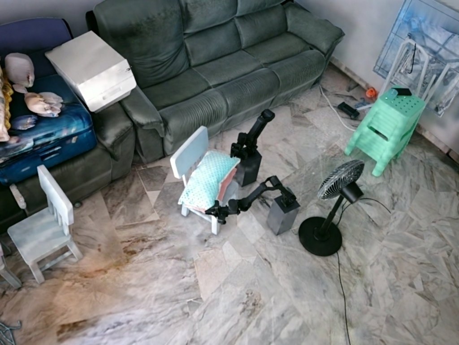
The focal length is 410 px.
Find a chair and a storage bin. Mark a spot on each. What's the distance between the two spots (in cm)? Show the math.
Chair: at (37, 239), depth ≈ 258.7 cm
Storage bin: at (116, 80), depth ≈ 275.7 cm
Difference in the image plane ≈ 112.7 cm
Depth difference = 275.7 - 258.7 = 17.0 cm
Distance = √(difference in the image plane² + depth difference²) = √(112.7² + 17.0²) = 114.0 cm
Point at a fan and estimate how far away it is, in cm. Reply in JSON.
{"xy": [315, 239], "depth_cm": 307.8}
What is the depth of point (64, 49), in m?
2.811
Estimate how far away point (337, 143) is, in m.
3.746
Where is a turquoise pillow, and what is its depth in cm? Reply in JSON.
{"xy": [202, 182], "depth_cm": 267.5}
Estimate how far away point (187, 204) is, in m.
2.791
